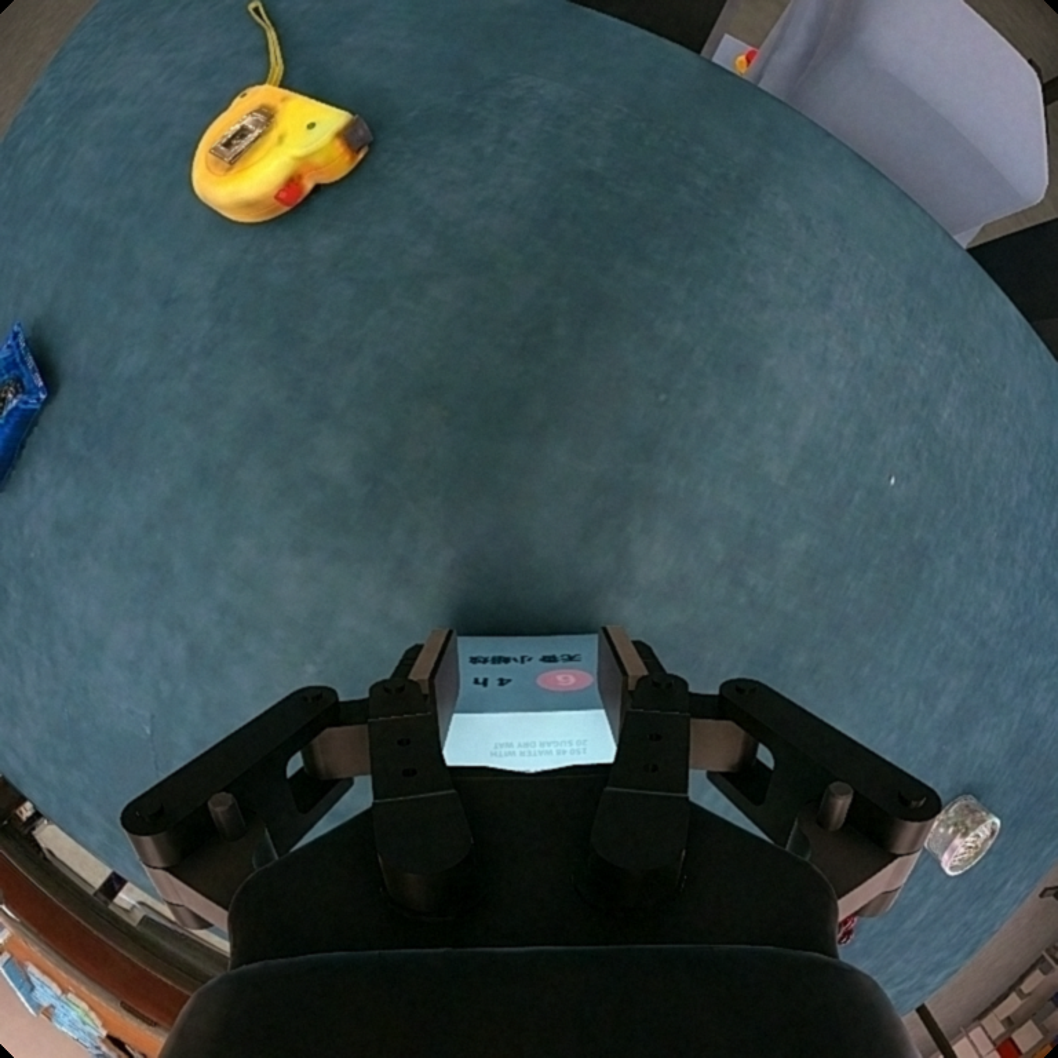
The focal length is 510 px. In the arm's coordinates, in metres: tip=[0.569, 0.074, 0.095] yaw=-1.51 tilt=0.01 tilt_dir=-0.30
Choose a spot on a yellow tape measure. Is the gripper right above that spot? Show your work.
Yellow tape measure: at (320, 139)
Spot straight below the gripper: (526, 589)
Error right in the picture ≈ -0.083 m
Error up in the picture ≈ 0.201 m
Picture right, in the arm's axes = (cos(yaw), sin(yaw)) = (cos(-1.51), sin(-1.51)) = (0.061, -0.998)
Picture up, in the arm's axes = (-sin(yaw), cos(yaw)) = (0.998, 0.061)
Move = error right · picture right + error up · picture up = -0.083 · (0.061, -0.998) + 0.201 · (0.998, 0.061) = (0.196, 0.095) m
New position = tip + move = (0.569, 0.074) + (0.196, 0.095) = (0.765, 0.169) m
Distance to move = √(0.196² + 0.095²) = 0.218 m
Lined up (within 0.02 m)? 0.218 ≥ 0.02, so no
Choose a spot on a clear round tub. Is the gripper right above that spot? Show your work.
Clear round tub: at (952, 828)
Spot straight below the gripper: (526, 589)
Error right in the picture ≈ 0.322 m
Error up in the picture ≈ -0.209 m
Picture right, in the arm's axes = (cos(yaw), sin(yaw)) = (cos(-1.51), sin(-1.51)) = (0.061, -0.998)
Picture up, in the arm's axes = (-sin(yaw), cos(yaw)) = (0.998, 0.061)
Move = error right · picture right + error up · picture up = 0.322 · (0.061, -0.998) + (-0.209) · (0.998, 0.061) = (-0.189, -0.334) m
New position = tip + move = (0.569, 0.074) + (-0.189, -0.334) = (0.380, -0.260) m
Distance to move = √((-0.189)² + (-0.334)²) = 0.384 m
Lined up (within 0.02 m)? 0.384 ≥ 0.02, so no
